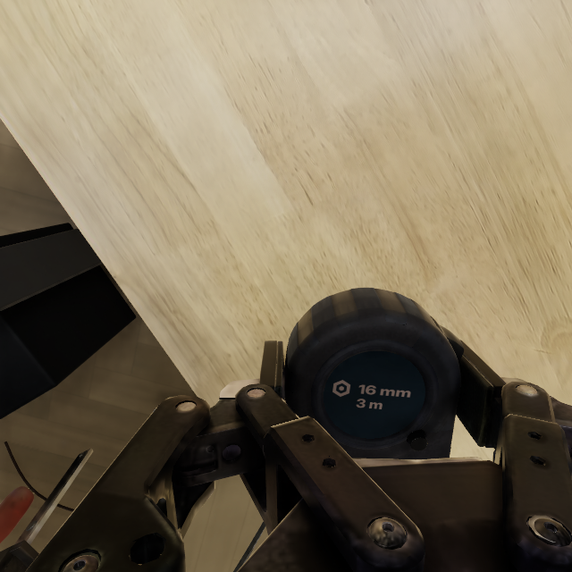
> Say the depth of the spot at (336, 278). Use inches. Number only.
11.8
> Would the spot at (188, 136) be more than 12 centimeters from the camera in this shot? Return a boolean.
true
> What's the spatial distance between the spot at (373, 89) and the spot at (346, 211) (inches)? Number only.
3.0
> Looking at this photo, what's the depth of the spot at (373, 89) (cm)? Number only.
26.9
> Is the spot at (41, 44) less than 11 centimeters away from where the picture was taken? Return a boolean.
false
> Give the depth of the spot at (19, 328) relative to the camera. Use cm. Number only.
63.5
